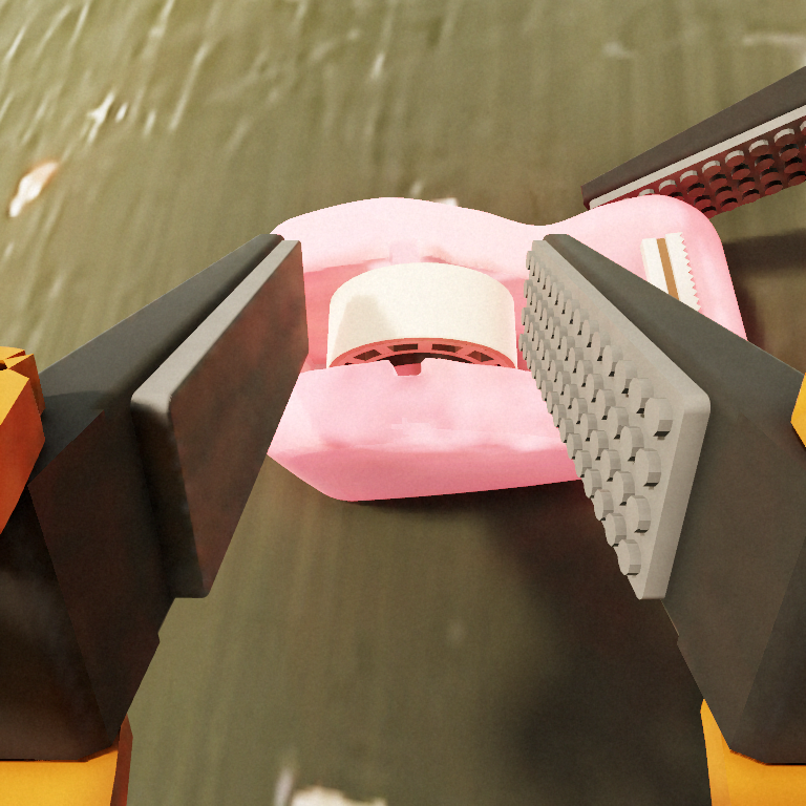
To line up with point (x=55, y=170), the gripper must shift left.
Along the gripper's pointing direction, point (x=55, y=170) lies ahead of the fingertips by 12.2 centimeters.
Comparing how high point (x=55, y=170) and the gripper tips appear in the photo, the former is higher.
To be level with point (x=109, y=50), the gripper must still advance 15.7 centimeters.
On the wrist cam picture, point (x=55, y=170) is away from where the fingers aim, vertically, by 1.1 centimeters up.
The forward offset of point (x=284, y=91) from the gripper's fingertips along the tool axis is 12.1 centimeters.
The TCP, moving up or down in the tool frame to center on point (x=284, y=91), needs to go 3.5 centimeters up.
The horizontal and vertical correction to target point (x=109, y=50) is 11.3 centimeters to the left and 5.0 centimeters up.
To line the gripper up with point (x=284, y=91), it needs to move 4.2 centimeters to the left.
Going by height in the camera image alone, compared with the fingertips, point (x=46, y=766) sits lower.
